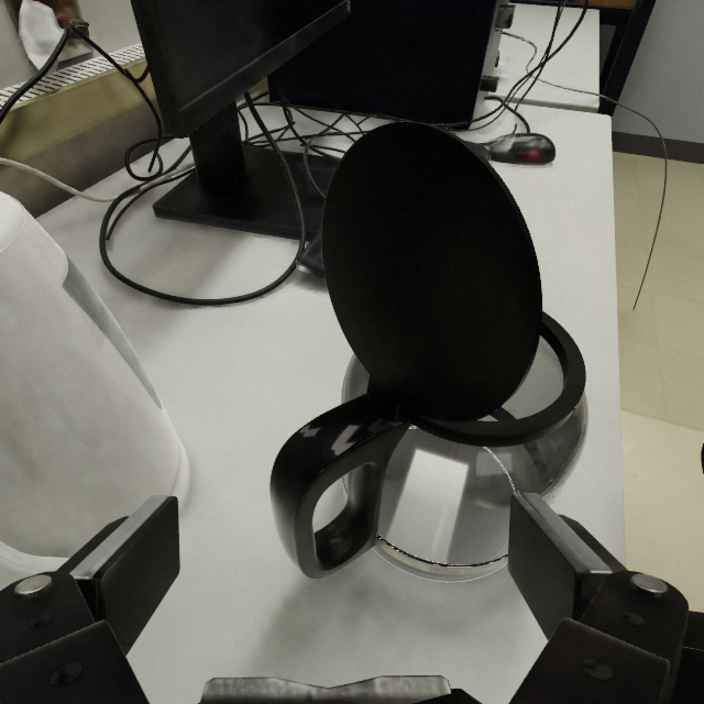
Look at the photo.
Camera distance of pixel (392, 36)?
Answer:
85.4 cm
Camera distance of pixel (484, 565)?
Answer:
29.1 cm
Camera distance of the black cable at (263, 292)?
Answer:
53.8 cm
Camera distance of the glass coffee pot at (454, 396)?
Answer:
18.4 cm
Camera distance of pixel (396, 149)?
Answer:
16.5 cm
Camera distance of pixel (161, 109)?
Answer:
38.6 cm
